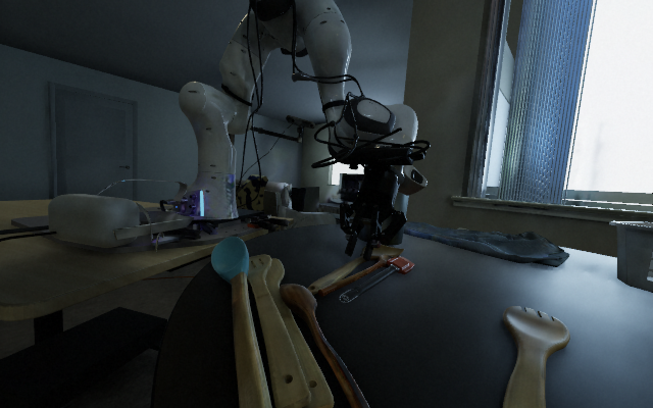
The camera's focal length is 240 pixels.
relative depth the point at x=126, y=300 wrt the wooden utensil located at x=323, y=283 (meters) ... 1.309
camera range to the point at x=400, y=368 (meters) ... 0.197
straight-line distance the red-headed spatula located at x=359, y=290 to the blue grey cloth located at x=544, y=252 (meters) ... 0.533
the blue grey cloth located at x=544, y=252 camera depth (meters) ... 0.564
the brown spoon located at x=299, y=303 vs the blue-headed spoon located at x=237, y=266 closest ... brown spoon
more remote of the red-headed spatula located at x=359, y=290 and the point at x=427, y=119 ... point at x=427, y=119
